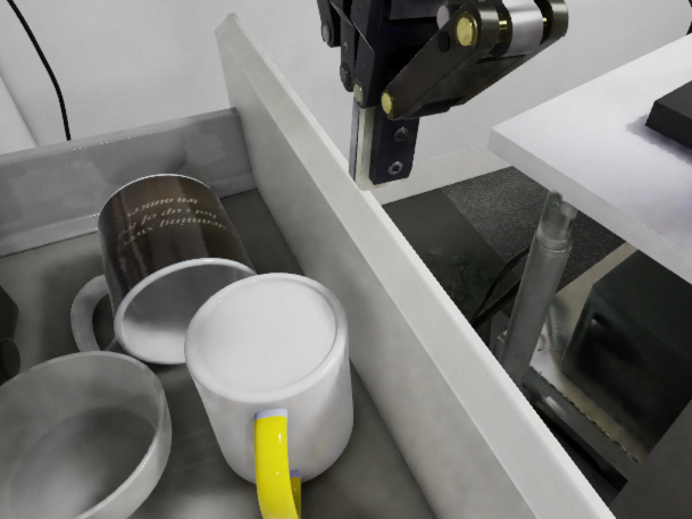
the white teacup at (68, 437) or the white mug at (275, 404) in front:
The white mug
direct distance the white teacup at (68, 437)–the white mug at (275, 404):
15.9 cm
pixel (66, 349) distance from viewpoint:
40.5 cm
